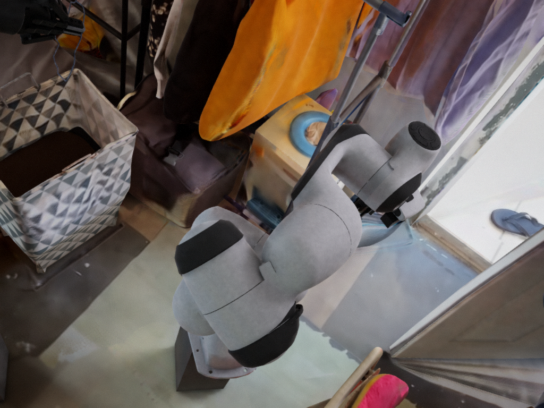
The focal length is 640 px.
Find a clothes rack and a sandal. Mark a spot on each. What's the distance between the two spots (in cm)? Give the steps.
Clothes rack: pixel (340, 118), depth ≈ 163.0 cm
Sandal: pixel (511, 220), depth ≈ 240.2 cm
Difference across the image ≈ 78.3 cm
Depth difference = 240.2 - 163.0 = 77.2 cm
Total distance = sqrt(difference across the image^2 + depth difference^2) = sqrt(78.3^2 + 77.2^2) = 110.0 cm
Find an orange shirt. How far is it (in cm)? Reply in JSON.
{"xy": [279, 63], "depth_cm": 154.9}
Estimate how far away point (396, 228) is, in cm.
215.0
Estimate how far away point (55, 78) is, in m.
1.649
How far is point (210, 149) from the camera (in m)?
1.891
